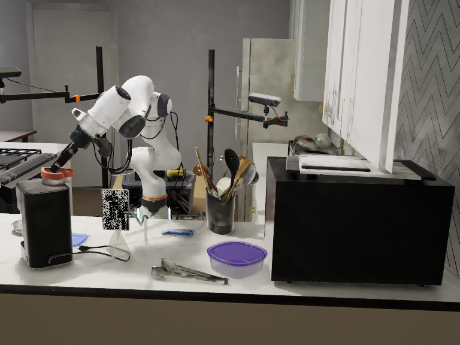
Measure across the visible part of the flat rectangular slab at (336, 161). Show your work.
Actual size ≈ 19.8 cm
Endpoints: (300, 160), (364, 163)
Size in pixels = √((364 - 300)² + (163 - 160)²) = 64 px
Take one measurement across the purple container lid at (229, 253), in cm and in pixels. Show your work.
Actual size ≈ 19.3 cm
Endpoints: (207, 253), (267, 253)
Size in pixels = 267 - 207 = 60 px
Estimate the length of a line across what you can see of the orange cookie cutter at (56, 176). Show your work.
Actual size ≈ 9.6 cm
Endpoints: (41, 176), (72, 176)
Size in pixels = 72 - 41 = 31 px
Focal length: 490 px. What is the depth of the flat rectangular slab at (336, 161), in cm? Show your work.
Distance from the camera = focal length · actual size / size in pixels = 490 · 19.8 / 64 = 151.6 cm
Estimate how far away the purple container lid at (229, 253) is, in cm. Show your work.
Distance from the camera = focal length · actual size / size in pixels = 490 · 19.3 / 60 = 157.6 cm
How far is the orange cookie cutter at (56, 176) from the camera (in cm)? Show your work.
Distance from the camera = focal length · actual size / size in pixels = 490 · 9.6 / 31 = 151.7 cm
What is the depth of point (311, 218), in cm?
142.0
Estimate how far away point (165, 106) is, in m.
2.04
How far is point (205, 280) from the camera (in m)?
1.48
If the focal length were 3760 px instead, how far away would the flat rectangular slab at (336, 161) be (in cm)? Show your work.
Distance from the camera = focal length · actual size / size in pixels = 3760 · 19.8 / 64 = 1163.2 cm
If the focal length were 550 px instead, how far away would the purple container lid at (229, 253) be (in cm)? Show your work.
Distance from the camera = focal length · actual size / size in pixels = 550 · 19.3 / 60 = 176.9 cm
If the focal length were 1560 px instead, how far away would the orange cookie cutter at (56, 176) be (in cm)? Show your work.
Distance from the camera = focal length · actual size / size in pixels = 1560 · 9.6 / 31 = 483.1 cm
